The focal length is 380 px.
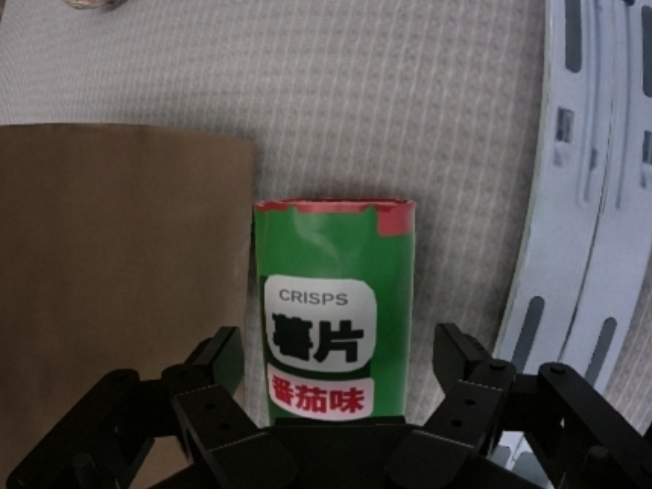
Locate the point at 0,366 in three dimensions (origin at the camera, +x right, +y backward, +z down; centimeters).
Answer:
(-9.7, -8.0, 3.5)

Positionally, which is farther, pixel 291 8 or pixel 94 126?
pixel 291 8

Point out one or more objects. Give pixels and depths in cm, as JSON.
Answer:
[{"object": "white folded laptop stand", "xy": [575, 225], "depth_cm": 13.8}]

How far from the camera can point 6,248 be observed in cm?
8.1

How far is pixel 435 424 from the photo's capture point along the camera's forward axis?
69 millimetres

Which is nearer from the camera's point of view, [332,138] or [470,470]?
[470,470]

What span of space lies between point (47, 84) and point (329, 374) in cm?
36.3

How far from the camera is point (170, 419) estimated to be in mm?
97

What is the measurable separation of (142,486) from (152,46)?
0.270 meters

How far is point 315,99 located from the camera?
0.187 m

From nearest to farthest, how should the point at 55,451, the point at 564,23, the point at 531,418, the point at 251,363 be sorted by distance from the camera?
the point at 55,451 → the point at 531,418 → the point at 564,23 → the point at 251,363

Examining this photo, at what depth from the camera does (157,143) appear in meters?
0.130

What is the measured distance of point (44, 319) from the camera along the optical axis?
0.317 ft

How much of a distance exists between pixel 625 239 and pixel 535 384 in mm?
88

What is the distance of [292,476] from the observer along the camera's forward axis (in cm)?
5.3

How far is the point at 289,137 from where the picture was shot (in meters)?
0.195

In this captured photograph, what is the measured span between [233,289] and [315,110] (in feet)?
0.338

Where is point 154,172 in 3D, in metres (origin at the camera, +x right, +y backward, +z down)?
(-0.065, -0.132, -0.028)
